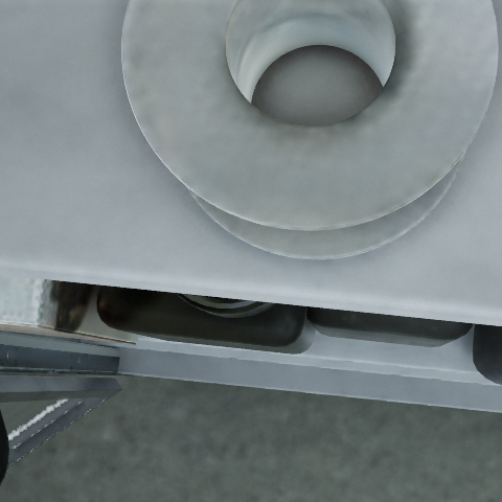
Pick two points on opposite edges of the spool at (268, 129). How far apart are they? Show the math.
True span ≈ 4.5 cm
Endpoints: (141, 129), (477, 129)
Span in the image = 477 - 141 = 336 px
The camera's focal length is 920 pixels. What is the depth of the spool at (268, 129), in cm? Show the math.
Distance = focal length × true span / span in the image = 920 × 4.5 / 336 = 12.3 cm
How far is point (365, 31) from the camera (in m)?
0.144
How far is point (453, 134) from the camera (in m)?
0.124
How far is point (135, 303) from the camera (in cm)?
43.6
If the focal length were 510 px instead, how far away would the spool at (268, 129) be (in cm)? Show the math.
Distance = focal length × true span / span in the image = 510 × 4.5 / 336 = 6.8 cm
